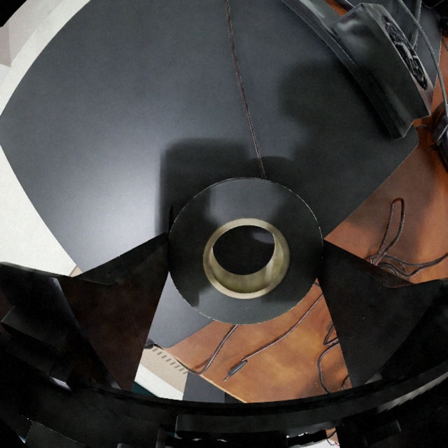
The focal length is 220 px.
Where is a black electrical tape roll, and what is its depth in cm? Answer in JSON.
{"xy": [268, 203], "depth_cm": 9.1}
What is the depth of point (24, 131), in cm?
12.3
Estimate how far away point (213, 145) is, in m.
0.125
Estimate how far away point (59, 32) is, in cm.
10.1
